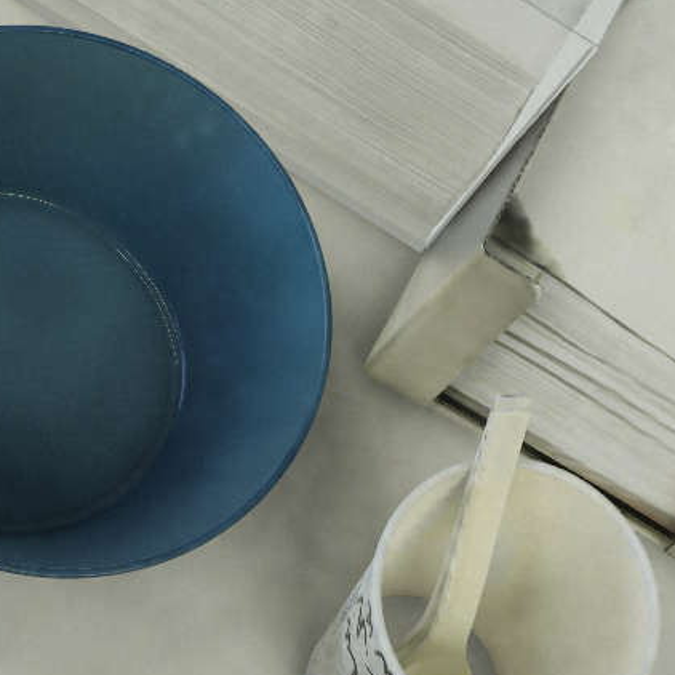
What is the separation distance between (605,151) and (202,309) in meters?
0.14

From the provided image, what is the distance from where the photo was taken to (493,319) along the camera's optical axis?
116.8cm

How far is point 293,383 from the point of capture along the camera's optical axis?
1166 mm

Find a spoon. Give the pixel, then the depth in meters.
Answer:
(427,621), 1.140 meters

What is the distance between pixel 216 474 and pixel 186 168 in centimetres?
9.9

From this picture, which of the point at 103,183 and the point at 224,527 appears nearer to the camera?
the point at 224,527

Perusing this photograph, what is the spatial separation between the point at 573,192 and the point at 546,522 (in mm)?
110

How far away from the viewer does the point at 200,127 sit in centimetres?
118.4

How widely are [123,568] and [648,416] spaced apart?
0.606 ft

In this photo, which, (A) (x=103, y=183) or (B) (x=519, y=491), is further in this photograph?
(A) (x=103, y=183)

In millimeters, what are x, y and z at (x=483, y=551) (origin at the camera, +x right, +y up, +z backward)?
(43, -63, -1121)

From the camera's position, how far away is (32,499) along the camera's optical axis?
46.58 inches

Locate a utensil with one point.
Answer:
[475, 544]

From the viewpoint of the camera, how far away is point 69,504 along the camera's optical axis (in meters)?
1.19

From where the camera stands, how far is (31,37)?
1168 mm

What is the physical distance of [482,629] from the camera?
1.20 metres

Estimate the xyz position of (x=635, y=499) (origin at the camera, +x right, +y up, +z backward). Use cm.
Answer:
(9.7, -5.3, -123.6)

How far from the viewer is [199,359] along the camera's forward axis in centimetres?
120.6
